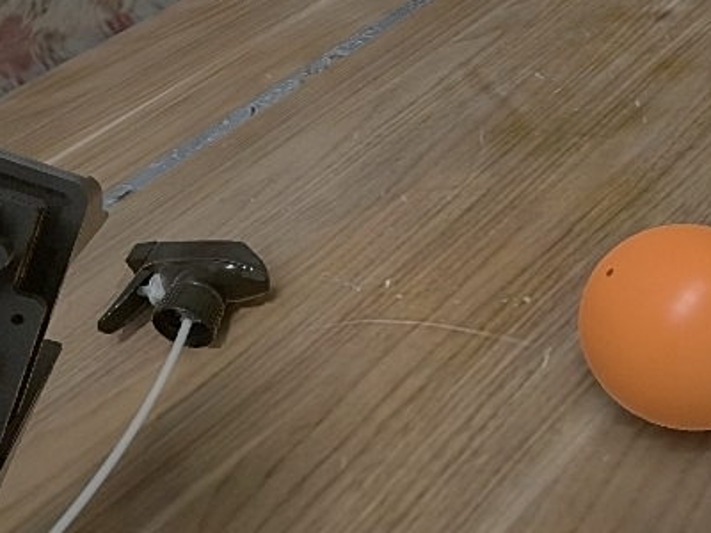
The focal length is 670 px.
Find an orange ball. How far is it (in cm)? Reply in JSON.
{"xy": [674, 317], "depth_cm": 21.7}
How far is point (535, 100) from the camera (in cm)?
43.8
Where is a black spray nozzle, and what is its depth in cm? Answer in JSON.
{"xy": [215, 281], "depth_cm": 34.6}
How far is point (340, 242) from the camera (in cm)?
38.2
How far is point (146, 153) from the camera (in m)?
0.500
